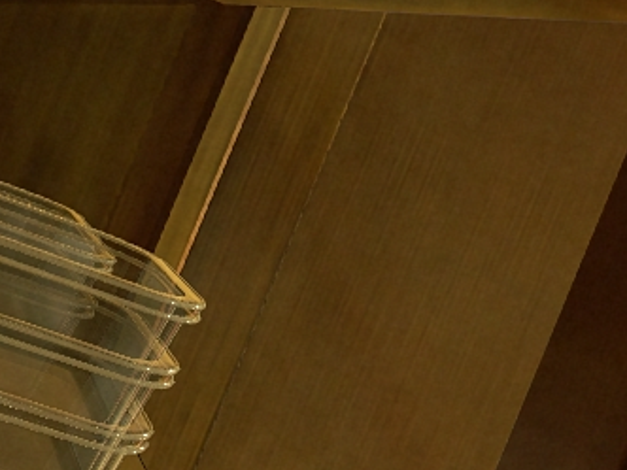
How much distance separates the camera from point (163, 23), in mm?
794 millimetres

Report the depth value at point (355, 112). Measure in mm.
790 millimetres

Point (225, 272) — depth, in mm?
800 millimetres

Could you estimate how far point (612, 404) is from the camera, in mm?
368 millimetres

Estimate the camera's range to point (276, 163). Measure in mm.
795 millimetres

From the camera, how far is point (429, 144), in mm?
784 millimetres

